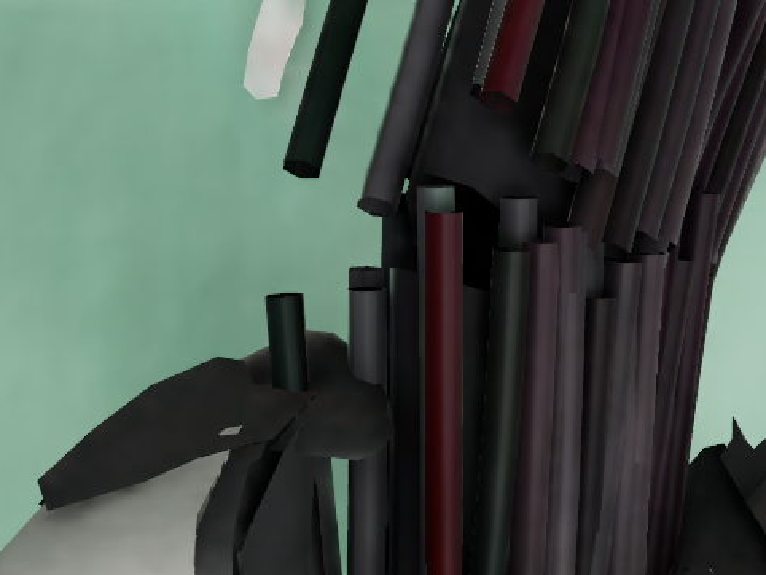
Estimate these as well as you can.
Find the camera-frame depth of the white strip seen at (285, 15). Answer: 202 millimeters
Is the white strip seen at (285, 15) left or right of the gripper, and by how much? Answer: left 35 millimeters
